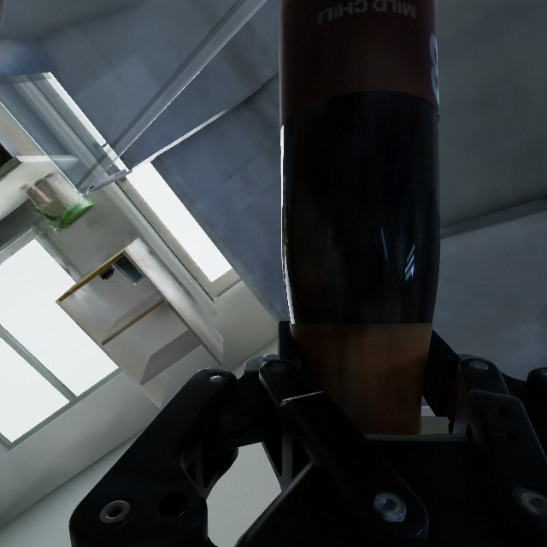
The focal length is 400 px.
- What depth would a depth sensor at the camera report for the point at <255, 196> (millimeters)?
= 365
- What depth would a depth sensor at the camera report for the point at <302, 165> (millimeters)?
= 135
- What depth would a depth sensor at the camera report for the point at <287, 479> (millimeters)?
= 102
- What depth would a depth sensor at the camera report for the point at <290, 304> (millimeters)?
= 144
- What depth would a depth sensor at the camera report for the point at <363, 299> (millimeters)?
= 124
